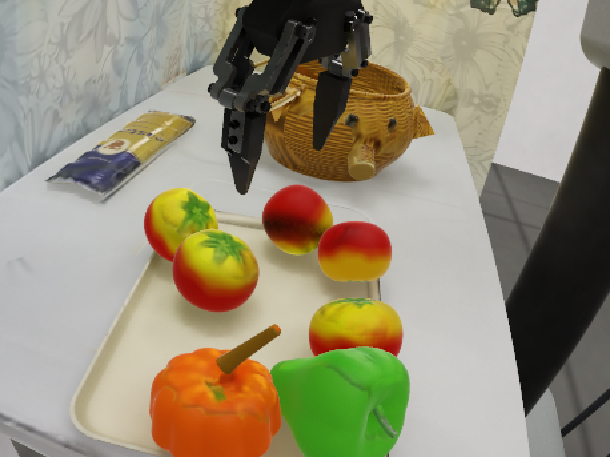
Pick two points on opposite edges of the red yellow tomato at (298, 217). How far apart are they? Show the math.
Real size ≈ 6.6 cm
Opposite edges: (273, 243), (320, 196)
Size in pixels = √((320 − 273)² + (243 − 196)²) = 66 px
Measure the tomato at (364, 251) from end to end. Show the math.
Real size ≈ 6.7 cm
Opposite edges: (318, 251), (391, 251)
Size in pixels = 391 − 318 = 73 px
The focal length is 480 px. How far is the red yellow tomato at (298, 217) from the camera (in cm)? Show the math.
Distance = focal length × real size ÷ size in pixels = 480 × 6.6 ÷ 66 = 48.0 cm
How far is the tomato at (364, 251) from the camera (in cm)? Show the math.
Distance = focal length × real size ÷ size in pixels = 480 × 6.7 ÷ 73 = 44.1 cm
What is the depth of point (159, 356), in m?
0.36
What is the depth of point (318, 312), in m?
0.35
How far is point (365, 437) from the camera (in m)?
0.27
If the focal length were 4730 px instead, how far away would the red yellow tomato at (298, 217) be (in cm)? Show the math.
Distance = focal length × real size ÷ size in pixels = 4730 × 6.6 ÷ 66 = 473.0 cm
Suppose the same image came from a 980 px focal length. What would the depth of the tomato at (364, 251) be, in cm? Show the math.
Distance = focal length × real size ÷ size in pixels = 980 × 6.7 ÷ 73 = 89.9 cm
